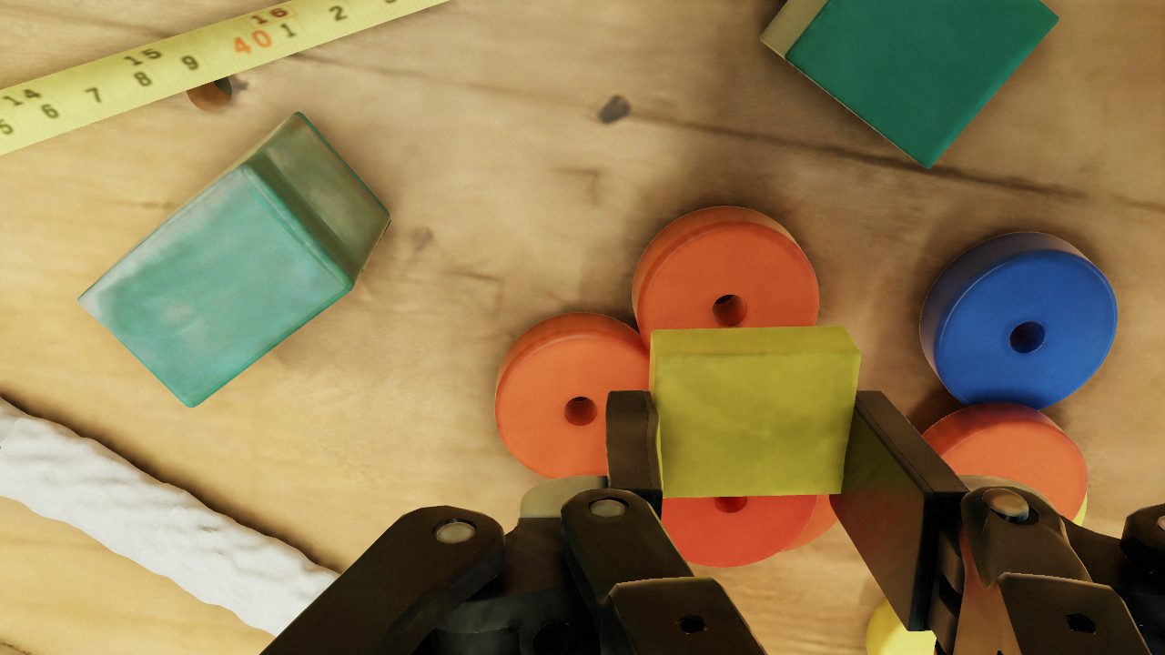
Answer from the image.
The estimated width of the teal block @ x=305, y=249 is 28 millimeters.
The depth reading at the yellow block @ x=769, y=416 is 158 millimeters.
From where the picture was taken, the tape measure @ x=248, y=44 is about 185 millimeters away.
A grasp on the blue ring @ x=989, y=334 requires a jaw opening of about 37 millimeters.
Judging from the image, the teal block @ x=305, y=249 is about 53 millimeters long.
